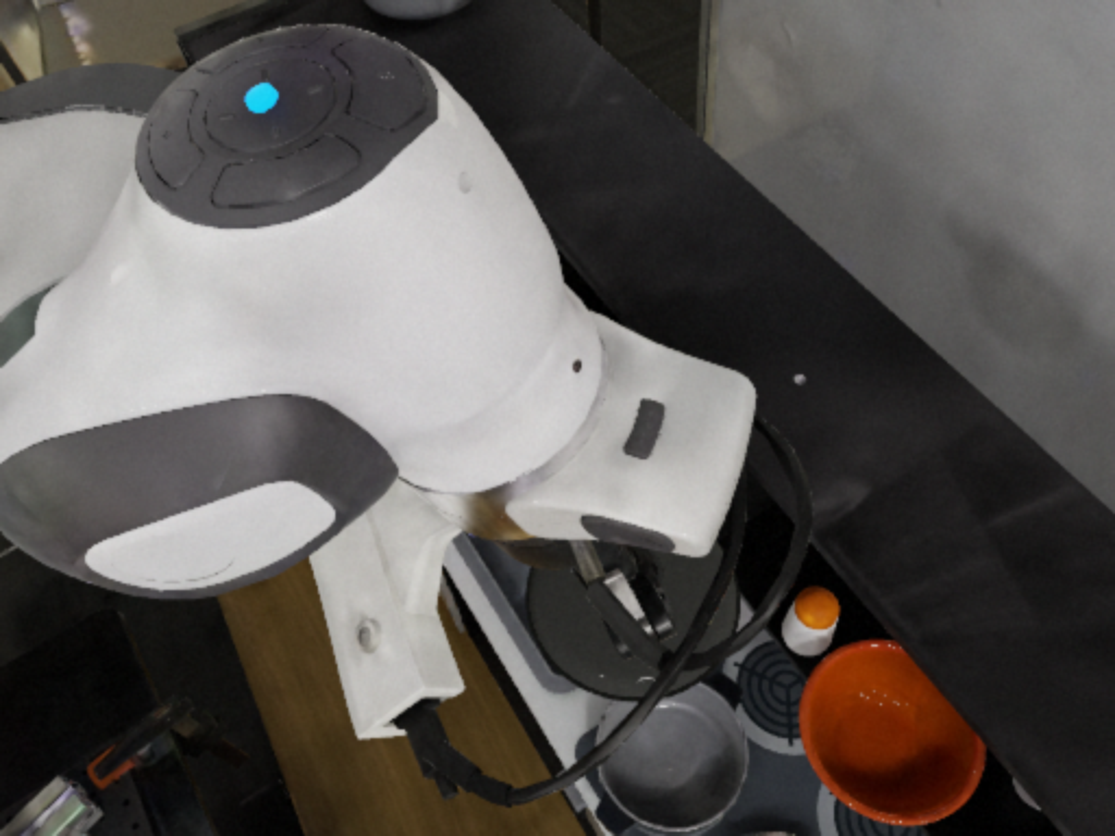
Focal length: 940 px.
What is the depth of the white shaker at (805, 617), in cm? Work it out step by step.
Real size ~ 3.2 cm
Edges: (788, 609), (833, 632)
Size in pixels = sqrt((833 - 788)**2 + (632 - 609)**2) = 51 px
Distance = focal length * real size / size in pixels = 940 * 3.2 / 51 = 59.0 cm
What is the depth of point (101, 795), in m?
0.90
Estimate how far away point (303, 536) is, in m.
0.27
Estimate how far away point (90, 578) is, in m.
0.27
